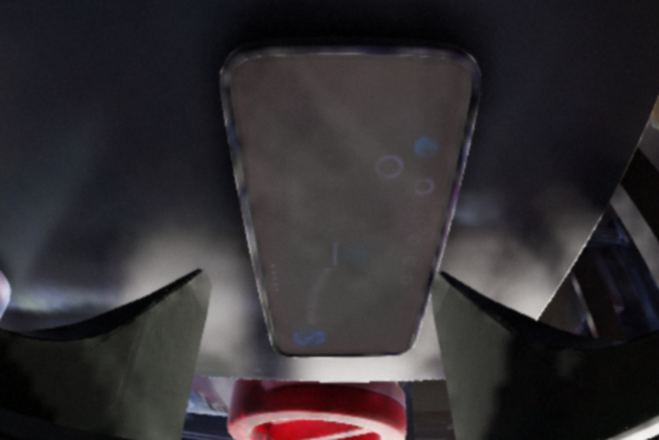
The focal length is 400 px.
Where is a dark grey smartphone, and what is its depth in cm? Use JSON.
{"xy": [383, 112], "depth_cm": 11.5}
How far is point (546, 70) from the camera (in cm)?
11.1
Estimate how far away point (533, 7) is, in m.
0.095
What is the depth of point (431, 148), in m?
0.124
